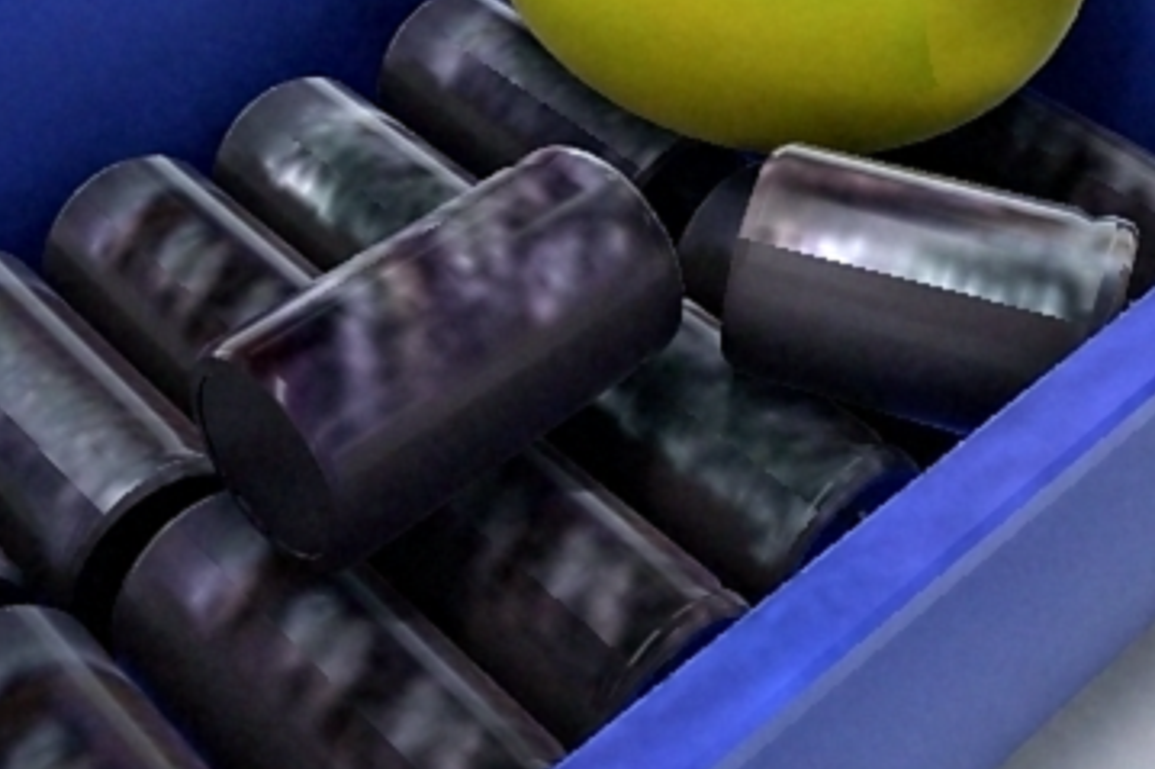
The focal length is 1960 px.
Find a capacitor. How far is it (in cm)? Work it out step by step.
Position in the image: (998, 281)
Opposite edges: (901, 418), (957, 180)
Size in the image = sqrt((957 - 901)**2 + (418 - 180)**2) = 244 px
True size ~ 2.7 cm
Depth = focal length * true size / size in the image = 1960 * 2.7 / 244 = 21.7 cm
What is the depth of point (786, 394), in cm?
22.8
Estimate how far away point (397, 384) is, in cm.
19.6
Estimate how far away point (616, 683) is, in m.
0.200
